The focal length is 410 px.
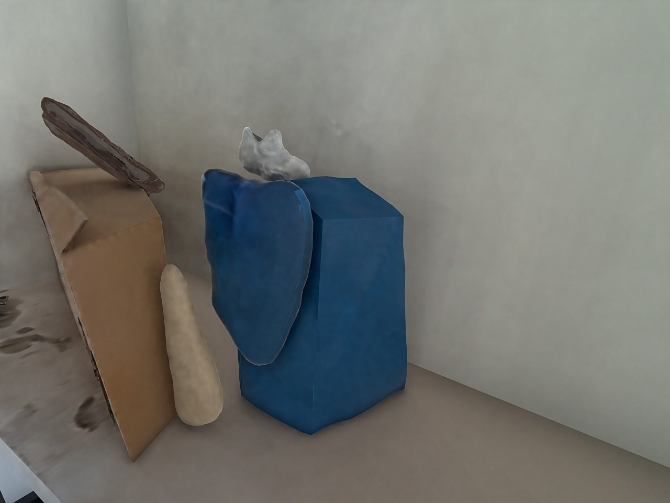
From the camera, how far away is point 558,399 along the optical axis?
324mm

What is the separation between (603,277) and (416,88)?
0.654 ft

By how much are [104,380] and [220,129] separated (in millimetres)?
321

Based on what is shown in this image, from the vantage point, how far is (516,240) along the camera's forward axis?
31.6cm

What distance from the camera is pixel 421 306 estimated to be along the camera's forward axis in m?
0.376

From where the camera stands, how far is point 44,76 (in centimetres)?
47.4

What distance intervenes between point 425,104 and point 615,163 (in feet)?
0.465

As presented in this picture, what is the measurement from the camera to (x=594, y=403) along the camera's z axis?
309 millimetres

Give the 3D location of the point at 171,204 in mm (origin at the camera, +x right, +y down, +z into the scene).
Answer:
(-226, -65, 567)

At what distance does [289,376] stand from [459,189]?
197 mm

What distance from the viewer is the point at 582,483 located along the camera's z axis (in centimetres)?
27.2

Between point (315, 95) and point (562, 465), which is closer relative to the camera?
point (562, 465)

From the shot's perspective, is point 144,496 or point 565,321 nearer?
point 144,496

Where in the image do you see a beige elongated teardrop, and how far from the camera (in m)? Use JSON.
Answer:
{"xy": [198, 366], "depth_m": 0.267}

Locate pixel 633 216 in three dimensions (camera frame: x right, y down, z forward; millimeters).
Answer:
(196, -23, 271)

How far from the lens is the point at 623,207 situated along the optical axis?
27.3 centimetres

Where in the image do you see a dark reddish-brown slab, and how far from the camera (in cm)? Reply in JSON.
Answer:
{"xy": [94, 146], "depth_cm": 37.8}

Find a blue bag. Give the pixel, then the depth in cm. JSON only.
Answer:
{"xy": [275, 280], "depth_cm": 25.0}

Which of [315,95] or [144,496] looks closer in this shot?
[144,496]

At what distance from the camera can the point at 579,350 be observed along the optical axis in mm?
307
